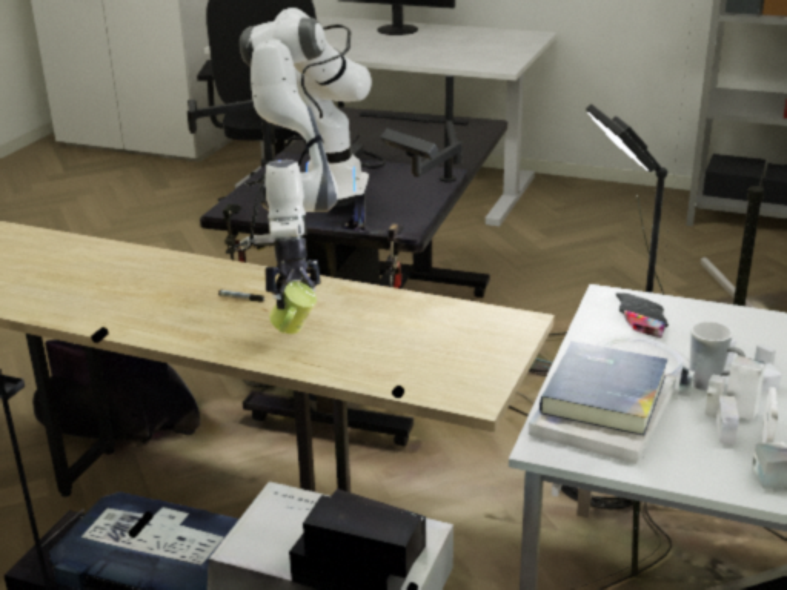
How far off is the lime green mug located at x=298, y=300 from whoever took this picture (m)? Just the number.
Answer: 2.48
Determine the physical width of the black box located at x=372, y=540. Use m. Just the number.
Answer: 0.11
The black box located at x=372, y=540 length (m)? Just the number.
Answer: 0.22
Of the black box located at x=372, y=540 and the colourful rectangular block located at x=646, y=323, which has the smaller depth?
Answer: black box
